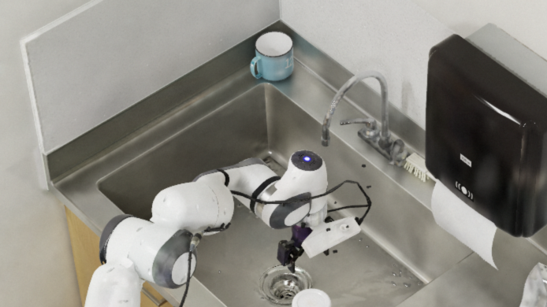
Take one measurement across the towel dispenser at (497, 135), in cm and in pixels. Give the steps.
True size ≈ 41.1 cm
Endpoints: (488, 220), (508, 34)
Apparent size = √((508 - 488)² + (220 - 34)²) = 187 px
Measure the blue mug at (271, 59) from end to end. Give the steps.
True size ≈ 12.8 cm
Endpoints: (271, 30), (271, 80)
Apparent size = 80 - 30 = 50 px
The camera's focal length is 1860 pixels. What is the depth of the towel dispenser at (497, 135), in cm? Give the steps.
Depth = focal length · true size / apparent size = 1860 · 41.1 / 187 = 408.8 cm
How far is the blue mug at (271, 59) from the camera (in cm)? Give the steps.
Depth = focal length · true size / apparent size = 1860 · 12.8 / 50 = 476.2 cm
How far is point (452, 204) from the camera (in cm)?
419.7
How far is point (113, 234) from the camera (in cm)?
370.9
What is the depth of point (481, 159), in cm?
400.8
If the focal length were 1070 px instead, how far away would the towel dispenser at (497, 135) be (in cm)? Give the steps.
Depth = focal length · true size / apparent size = 1070 · 41.1 / 187 = 235.2 cm
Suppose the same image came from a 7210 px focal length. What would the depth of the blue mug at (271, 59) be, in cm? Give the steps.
Depth = focal length · true size / apparent size = 7210 · 12.8 / 50 = 1845.8 cm
